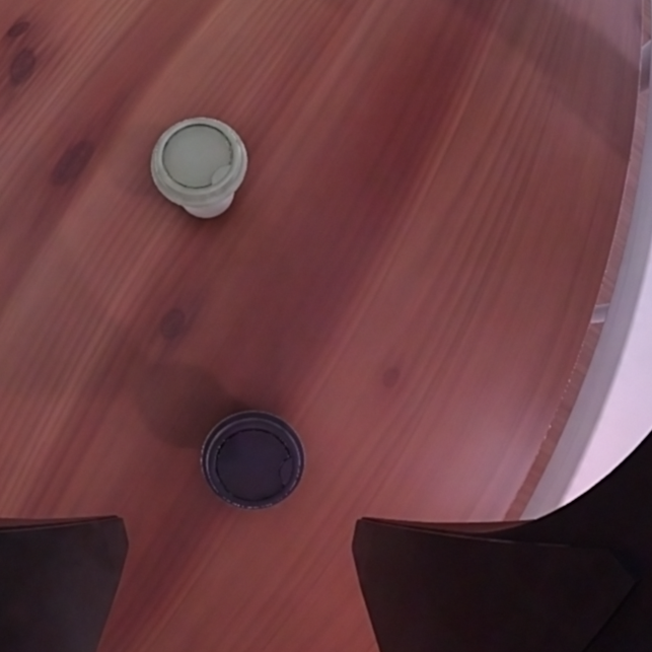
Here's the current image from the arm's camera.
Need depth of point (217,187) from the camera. About 15.6 centimetres from the camera.
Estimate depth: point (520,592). About 4.5 centimetres from the camera.
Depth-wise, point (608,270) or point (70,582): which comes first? Point (70,582) is closest.
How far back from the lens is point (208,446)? It's 15.4 centimetres away.
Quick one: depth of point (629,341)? Looks like 21.2 centimetres.
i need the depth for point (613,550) Around 3.3 centimetres.
